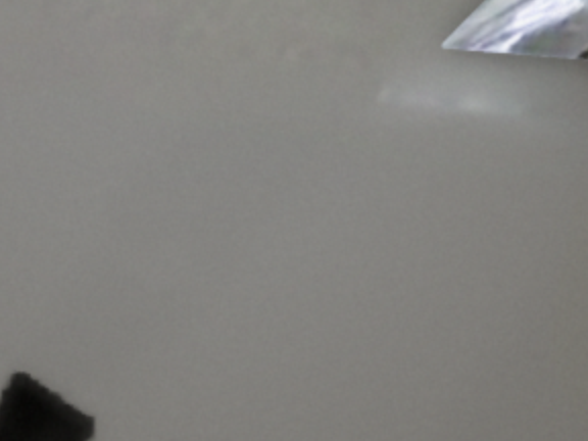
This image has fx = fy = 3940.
Prompt: The point at column 99, row 119 — depth in centimeters? Leave out the unit.
Response: 149

Prompt: Find the depth of the point at column 409, row 186. Answer in centimeters. Leave out the unit.
Response: 147

Prompt: From the point at column 444, row 23, how far is the point at column 99, row 119 in centimeters? Leave out the unit.
Response: 13

